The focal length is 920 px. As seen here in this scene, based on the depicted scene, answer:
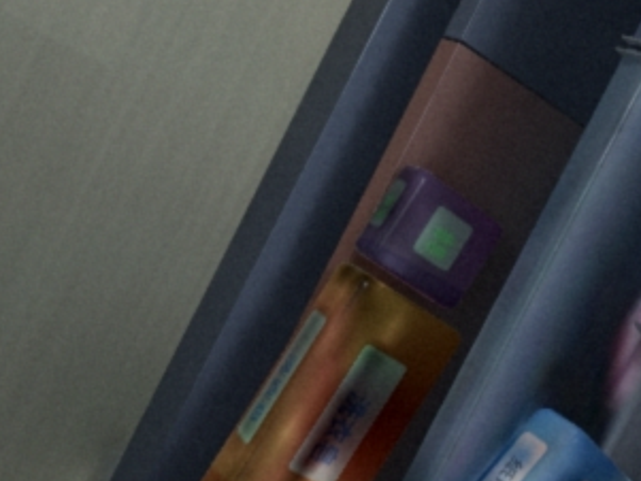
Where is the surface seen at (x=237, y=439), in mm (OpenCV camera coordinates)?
(-90, 219, 1008)

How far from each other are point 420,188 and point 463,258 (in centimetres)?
10.2

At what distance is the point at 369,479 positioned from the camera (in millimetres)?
1036

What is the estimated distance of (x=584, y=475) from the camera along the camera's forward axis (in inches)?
28.88

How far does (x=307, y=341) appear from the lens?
996mm

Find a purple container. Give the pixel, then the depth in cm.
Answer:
[456, 233], 102.9 cm

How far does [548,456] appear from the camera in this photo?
2.377 feet

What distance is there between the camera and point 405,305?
3.292ft

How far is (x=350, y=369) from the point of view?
99.4cm

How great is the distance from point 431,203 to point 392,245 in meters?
0.063

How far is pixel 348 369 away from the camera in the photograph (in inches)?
39.10

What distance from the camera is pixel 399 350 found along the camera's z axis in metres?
1.012

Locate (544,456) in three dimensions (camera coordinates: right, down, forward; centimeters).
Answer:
(18.0, 17.4, 72.7)

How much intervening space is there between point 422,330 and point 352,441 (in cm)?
14.6
